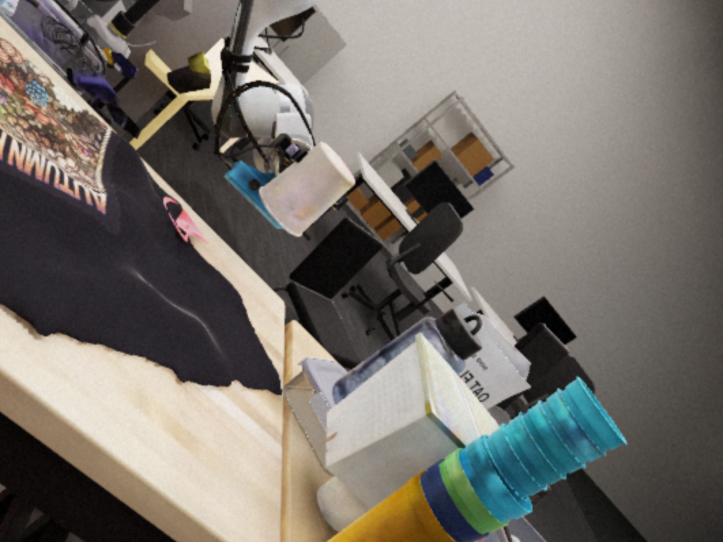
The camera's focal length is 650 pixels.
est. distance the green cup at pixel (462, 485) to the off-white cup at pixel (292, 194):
0.50m.
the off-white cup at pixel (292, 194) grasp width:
0.09m.
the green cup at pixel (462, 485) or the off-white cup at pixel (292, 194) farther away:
The off-white cup.
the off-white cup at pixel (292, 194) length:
0.14m.
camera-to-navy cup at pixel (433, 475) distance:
0.67m.
